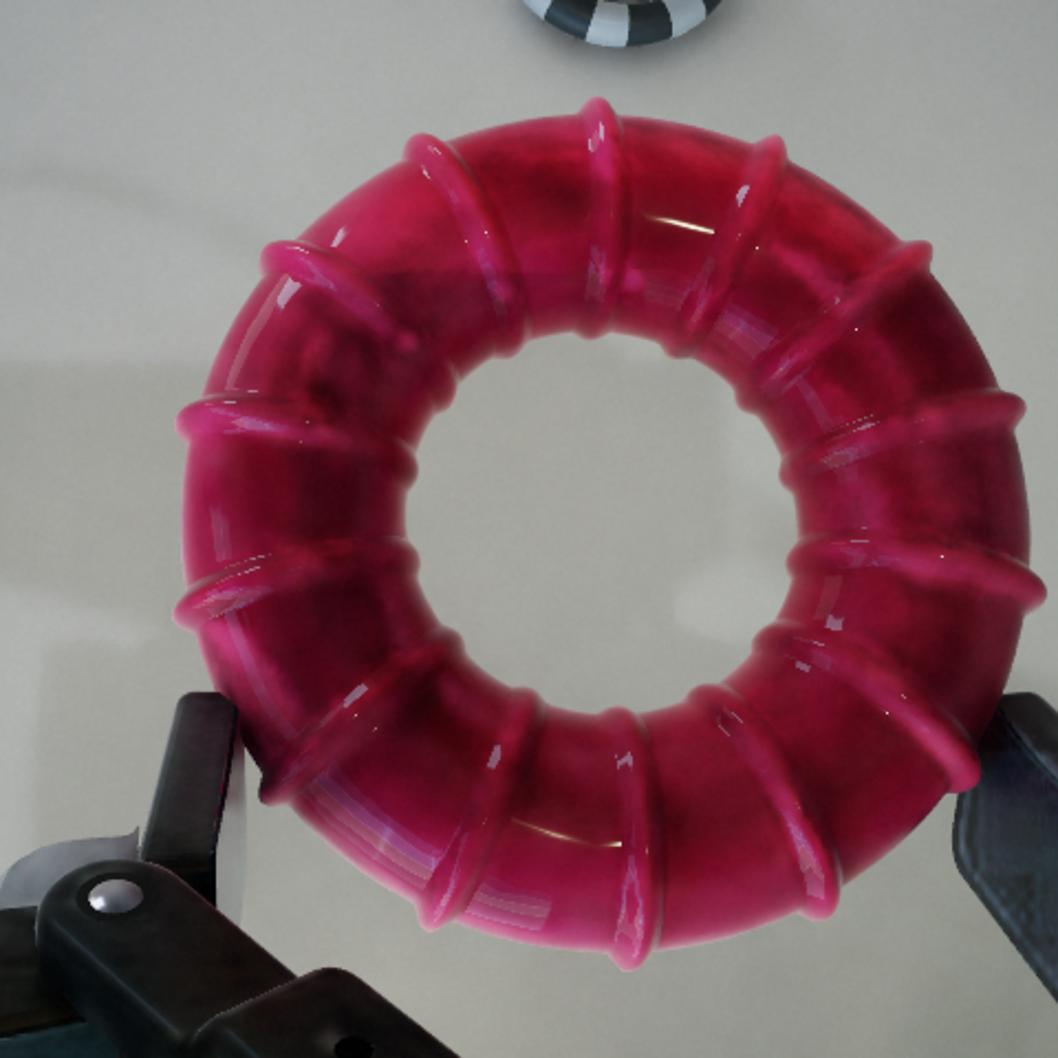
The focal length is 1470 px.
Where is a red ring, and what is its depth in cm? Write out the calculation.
Location: (679, 214)
Edge pixels: (185, 444), (1022, 622)
Span in the image = √((1022 - 185)² + (622 - 444)²) = 856 px
Real span ≈ 8.9 cm
Distance from the camera = focal length × real span / span in the image = 1470 × 8.9 / 856 = 15.3 cm
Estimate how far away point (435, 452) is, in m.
0.336
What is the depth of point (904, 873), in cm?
32.2
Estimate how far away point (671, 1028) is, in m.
0.313
